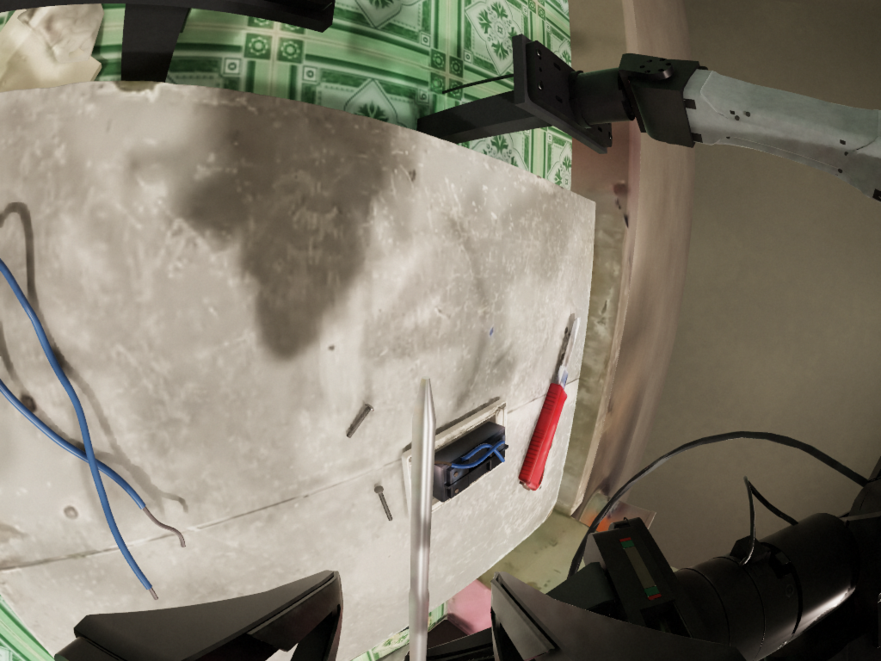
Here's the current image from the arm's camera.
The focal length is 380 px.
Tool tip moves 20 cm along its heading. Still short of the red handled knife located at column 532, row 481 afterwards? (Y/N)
Y

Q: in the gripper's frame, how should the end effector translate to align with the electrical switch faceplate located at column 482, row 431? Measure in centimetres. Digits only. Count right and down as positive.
[4.2, -0.5]

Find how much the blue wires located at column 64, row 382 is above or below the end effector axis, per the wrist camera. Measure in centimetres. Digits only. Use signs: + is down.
-5.8

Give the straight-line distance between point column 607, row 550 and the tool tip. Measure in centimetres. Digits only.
7.7

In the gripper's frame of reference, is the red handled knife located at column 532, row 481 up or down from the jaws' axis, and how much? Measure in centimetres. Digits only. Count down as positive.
7.4

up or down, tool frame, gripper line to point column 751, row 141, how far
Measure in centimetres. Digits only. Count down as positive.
-24.8

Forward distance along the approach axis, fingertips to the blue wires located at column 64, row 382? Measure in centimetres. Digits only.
0.8

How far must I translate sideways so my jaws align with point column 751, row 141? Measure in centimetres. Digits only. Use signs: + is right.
27.4

